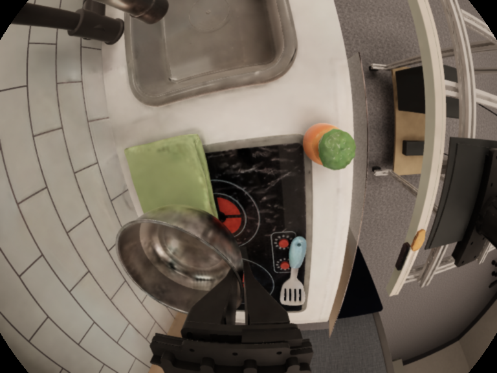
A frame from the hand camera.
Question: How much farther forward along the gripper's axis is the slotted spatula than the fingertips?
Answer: 52 mm.

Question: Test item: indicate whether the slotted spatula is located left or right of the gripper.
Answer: Right.

